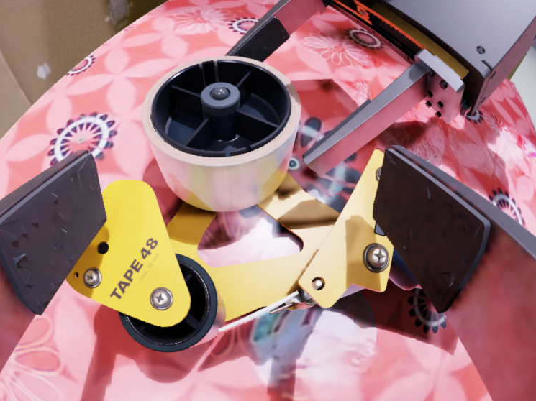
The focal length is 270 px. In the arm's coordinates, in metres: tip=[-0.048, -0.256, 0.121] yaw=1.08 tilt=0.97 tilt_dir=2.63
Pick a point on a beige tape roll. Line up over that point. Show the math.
Beige tape roll: pixel (272, 163)
Where the gripper would land: (233, 260)
Offset right in the picture ~ 0.017 m
Offset up in the picture ~ 0.035 m
Picture right, in the arm's axes = (cos(yaw), sin(yaw)) = (cos(1.08), sin(1.08)) = (0.471, 0.882)
Picture up, in the arm's axes = (-sin(yaw), cos(yaw)) = (-0.882, 0.471)
Move = offset right * picture right + offset up * picture up = 0.017 * (0.471, 0.882) + 0.035 * (-0.882, 0.471) = (-0.023, 0.031) m
New position = tip + move = (-0.048, -0.256) + (-0.023, 0.031) = (-0.071, -0.225) m
Distance to move = sqrt((-0.023)**2 + 0.031**2) = 0.039 m
Lined up already (within 0.02 m)? 0.039 >= 0.02, so no
